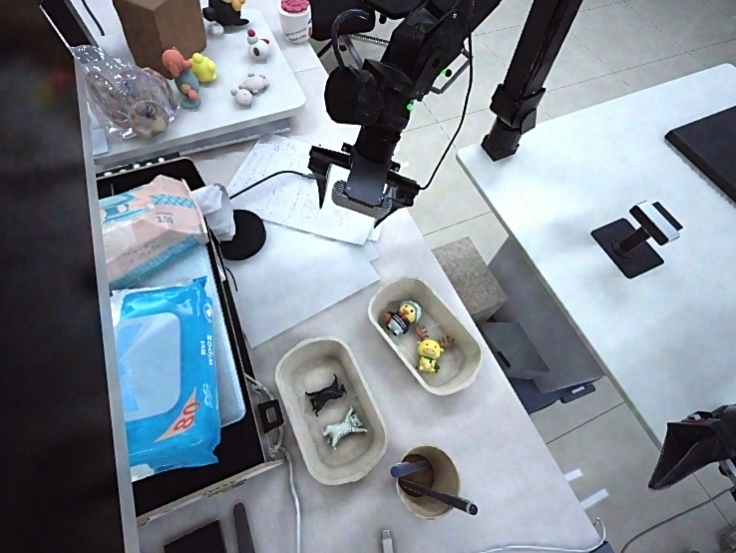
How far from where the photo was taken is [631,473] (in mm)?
1178

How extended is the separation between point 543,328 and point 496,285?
16.8 cm

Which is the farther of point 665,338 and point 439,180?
point 439,180

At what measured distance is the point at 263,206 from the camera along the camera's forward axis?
0.667 m

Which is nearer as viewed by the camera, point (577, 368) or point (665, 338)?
point (665, 338)

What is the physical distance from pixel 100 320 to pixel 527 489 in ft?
1.803

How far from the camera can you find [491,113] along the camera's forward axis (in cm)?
191.3

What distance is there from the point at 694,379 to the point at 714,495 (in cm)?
102.4

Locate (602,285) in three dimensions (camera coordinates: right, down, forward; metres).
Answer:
(0.417, 0.017, 0.629)

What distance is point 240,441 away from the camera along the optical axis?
0.400 meters

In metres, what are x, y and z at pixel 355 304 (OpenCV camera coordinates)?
(-0.022, 0.048, 0.594)

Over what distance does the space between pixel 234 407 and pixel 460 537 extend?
337mm

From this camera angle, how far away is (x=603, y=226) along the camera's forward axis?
0.679 m

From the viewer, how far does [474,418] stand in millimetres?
525

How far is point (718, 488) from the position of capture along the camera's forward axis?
3.843ft

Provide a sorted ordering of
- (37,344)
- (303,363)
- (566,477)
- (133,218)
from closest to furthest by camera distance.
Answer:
(37,344)
(133,218)
(303,363)
(566,477)

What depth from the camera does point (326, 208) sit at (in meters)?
0.671
